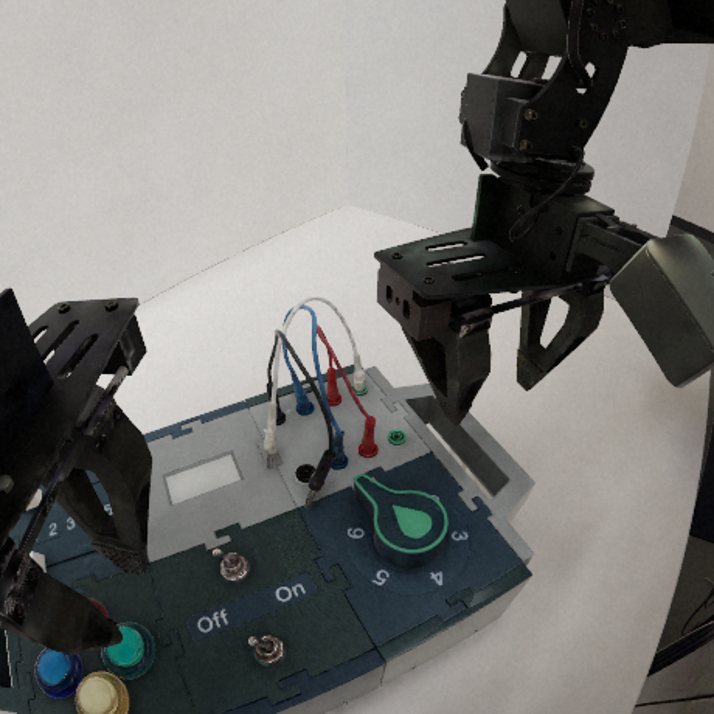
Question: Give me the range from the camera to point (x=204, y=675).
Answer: about 184 mm

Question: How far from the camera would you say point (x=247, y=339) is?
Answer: about 550 mm

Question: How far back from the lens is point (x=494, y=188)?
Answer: about 195 mm

